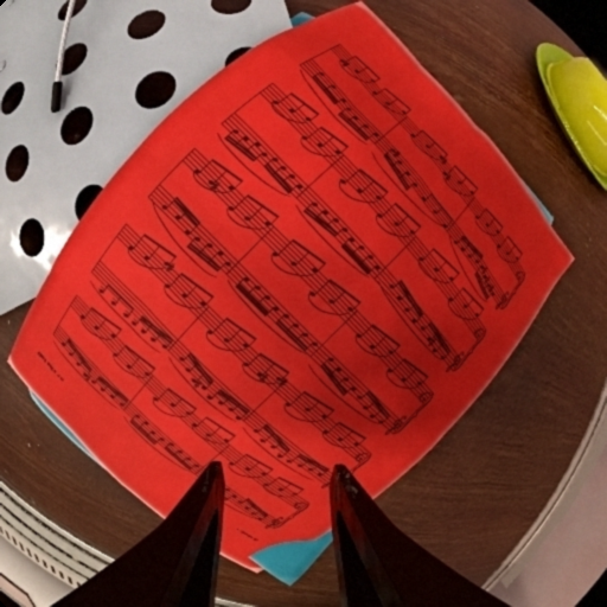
Measured from the camera, the spot at pixel 555,340 sits behind the spot at pixel 56,227 by 4.3 centimeters.
The green plate at 564,126 sits 12.2 centimeters from the camera.
Straight-line distance, the blue music sheet at 287,567 to the red music sheet at 339,262: 18.3 centimeters.
The spot at pixel 555,340 and the green plate at 564,126 sit about 15.5 centimeters from each other.
Relative to the camera, the red music sheet at 339,262 sits at a depth of 12.6 centimeters.
The camera sees the blue music sheet at 287,567 at a depth of 12.9 centimeters.
The spot at pixel 317,261 is at a depth of 12.5 centimeters.
From the viewpoint of this photo, the spot at pixel 477,282 is 13.3 centimeters away.
